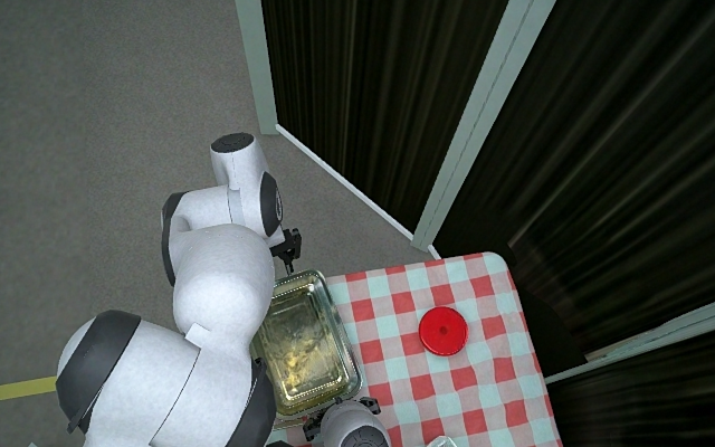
> More than 3 in wide: is that true of the red round lid at (442, 332)? Return a boolean.
true
> From where this photo was taken, how far away is the red round lid at (442, 332)?
~46.7 in
